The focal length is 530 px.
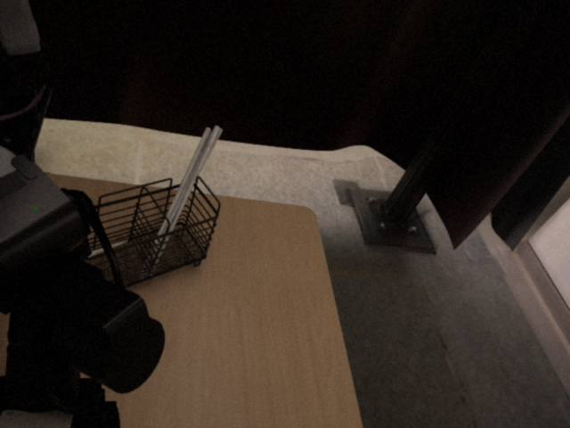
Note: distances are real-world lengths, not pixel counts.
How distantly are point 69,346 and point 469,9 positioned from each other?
1605 mm

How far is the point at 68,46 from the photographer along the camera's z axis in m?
1.46

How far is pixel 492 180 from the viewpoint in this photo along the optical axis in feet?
5.42

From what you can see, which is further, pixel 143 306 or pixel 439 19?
pixel 439 19

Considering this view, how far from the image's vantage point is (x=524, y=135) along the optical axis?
154.2 cm

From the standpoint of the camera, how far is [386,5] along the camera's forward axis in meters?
1.58

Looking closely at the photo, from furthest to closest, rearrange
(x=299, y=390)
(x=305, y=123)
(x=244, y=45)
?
(x=305, y=123) → (x=244, y=45) → (x=299, y=390)

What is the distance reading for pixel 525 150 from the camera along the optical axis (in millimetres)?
1529

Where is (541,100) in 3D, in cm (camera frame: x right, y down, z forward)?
(71.9, -31.8, 148.9)

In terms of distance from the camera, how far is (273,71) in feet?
5.46

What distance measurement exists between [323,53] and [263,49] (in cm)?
19.1

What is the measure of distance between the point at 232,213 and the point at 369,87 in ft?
3.28

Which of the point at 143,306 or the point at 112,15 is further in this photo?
the point at 112,15

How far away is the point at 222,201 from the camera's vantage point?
0.98m

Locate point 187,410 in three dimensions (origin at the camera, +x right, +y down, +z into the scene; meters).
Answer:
(-0.127, 0.256, 0.694)

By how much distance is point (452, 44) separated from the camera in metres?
1.70

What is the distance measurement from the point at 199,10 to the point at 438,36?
769 millimetres

